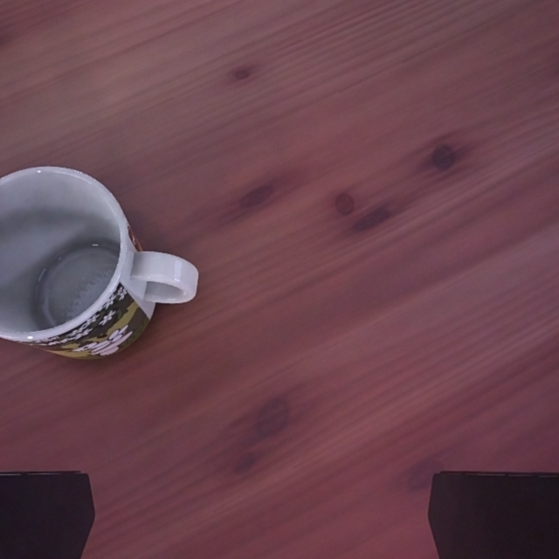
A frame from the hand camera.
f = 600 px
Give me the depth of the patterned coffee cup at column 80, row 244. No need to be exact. 33 cm
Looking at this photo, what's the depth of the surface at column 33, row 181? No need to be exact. 28 cm
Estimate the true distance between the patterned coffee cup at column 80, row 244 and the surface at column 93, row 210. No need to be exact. 4 cm
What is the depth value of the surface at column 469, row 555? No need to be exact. 10 cm
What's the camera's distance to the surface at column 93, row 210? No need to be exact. 30 cm
